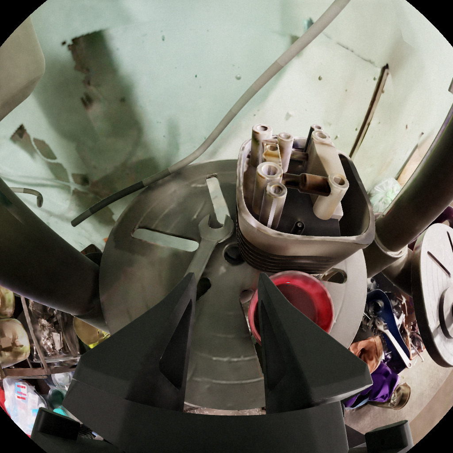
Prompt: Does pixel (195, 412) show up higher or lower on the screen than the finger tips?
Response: In the image, pixel (195, 412) appears lower than the finger tips.

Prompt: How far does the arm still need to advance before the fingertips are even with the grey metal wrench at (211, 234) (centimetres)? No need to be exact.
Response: Around 8 cm forward.

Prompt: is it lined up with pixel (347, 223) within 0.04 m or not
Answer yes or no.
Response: no

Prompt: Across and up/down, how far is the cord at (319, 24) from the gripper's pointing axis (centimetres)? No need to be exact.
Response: The in-plane displacement from the gripper axis to the cord at (319, 24) amounts to 7 cm to the right and 17 cm up.

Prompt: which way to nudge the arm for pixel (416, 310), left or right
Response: Going by the photo, right.

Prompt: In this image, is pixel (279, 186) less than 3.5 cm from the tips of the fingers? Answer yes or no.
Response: no

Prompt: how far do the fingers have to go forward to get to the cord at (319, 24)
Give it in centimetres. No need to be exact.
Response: Estimated 7 cm.

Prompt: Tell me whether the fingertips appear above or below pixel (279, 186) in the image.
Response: In the image, the fingertips are below pixel (279, 186).

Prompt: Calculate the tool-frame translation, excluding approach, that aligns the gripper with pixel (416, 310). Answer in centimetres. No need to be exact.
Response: To line the gripper up with pixel (416, 310) in its own frame, it should move 33 cm to the right and 15 cm down.

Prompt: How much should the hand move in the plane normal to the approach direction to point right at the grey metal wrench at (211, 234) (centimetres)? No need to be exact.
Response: The gripper should go 2 cm to the left and 2 cm down.

